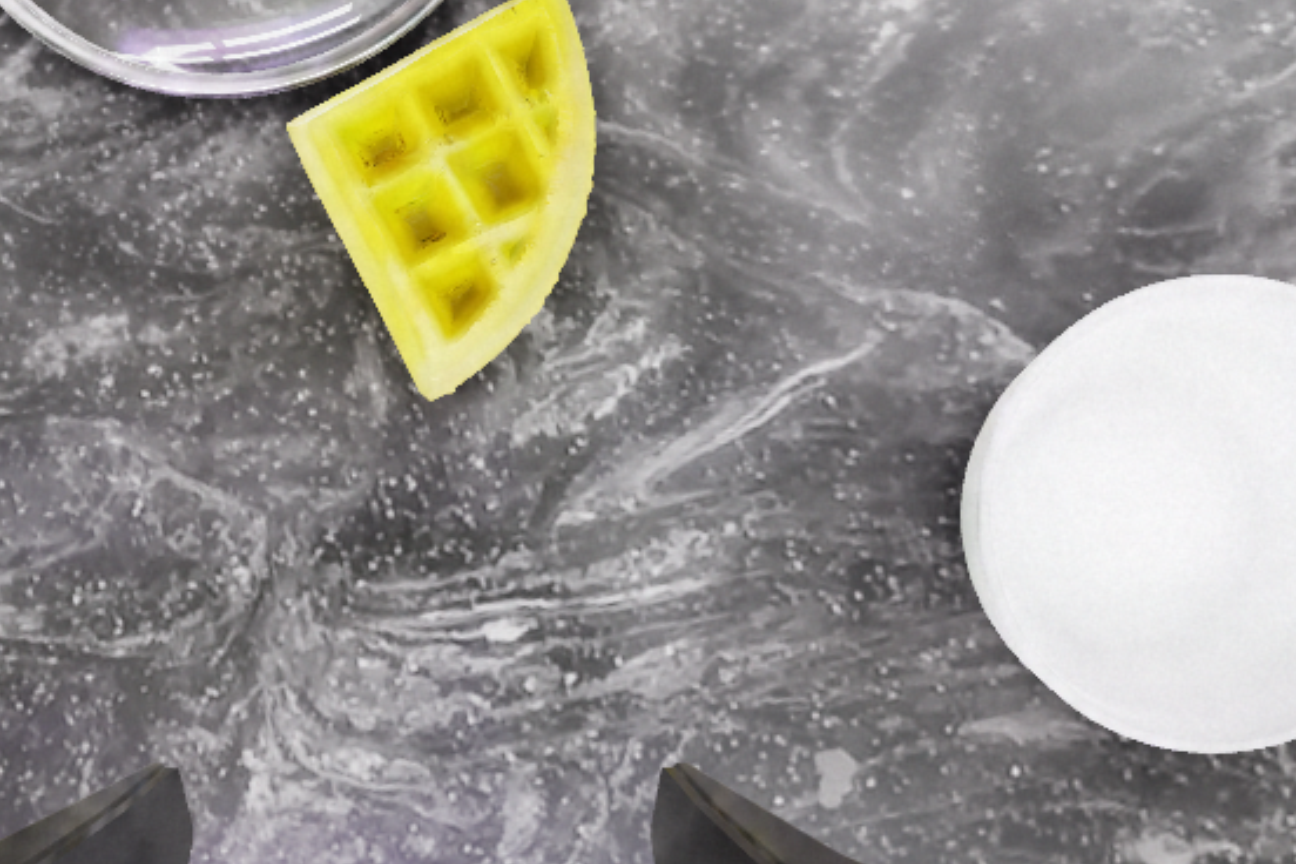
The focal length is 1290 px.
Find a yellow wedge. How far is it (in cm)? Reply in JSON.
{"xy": [498, 104], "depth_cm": 33.1}
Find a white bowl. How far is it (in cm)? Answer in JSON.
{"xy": [1165, 522], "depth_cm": 36.3}
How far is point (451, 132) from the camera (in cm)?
33.3
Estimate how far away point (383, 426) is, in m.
0.367
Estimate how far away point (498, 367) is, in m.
0.366
